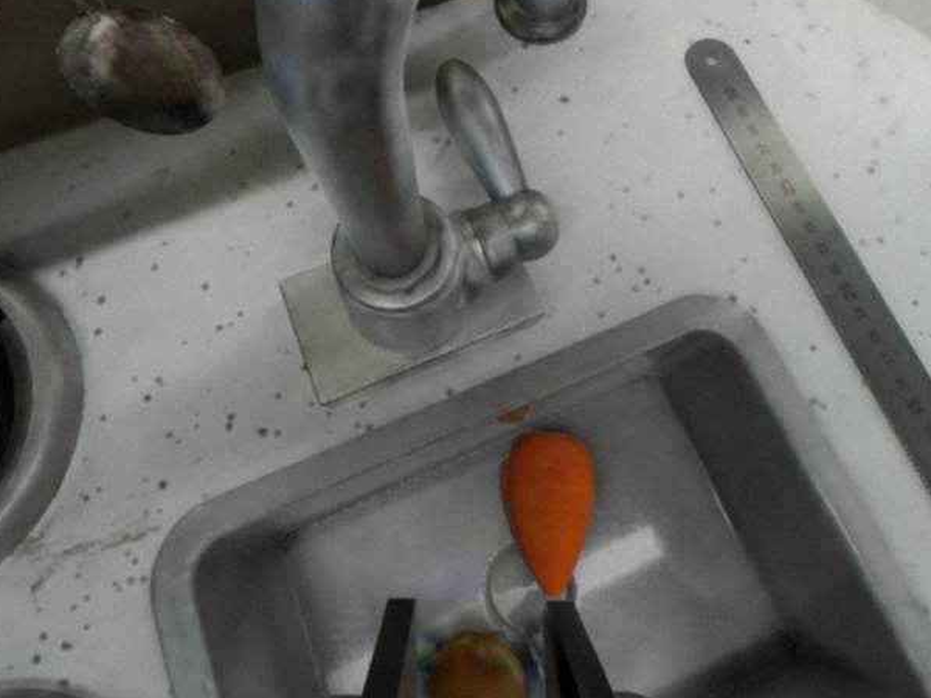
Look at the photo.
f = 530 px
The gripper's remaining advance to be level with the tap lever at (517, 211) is 2.1 in.
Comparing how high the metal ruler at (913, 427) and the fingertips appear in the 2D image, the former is higher.
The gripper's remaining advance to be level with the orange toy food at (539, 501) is 4.9 in.
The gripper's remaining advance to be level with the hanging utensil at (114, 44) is 1.0 in.
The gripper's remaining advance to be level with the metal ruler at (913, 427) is 3.4 in.
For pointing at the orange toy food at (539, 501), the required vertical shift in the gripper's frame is down.
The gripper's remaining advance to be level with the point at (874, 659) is 3.1 in.
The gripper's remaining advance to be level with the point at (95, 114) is 4.7 in.
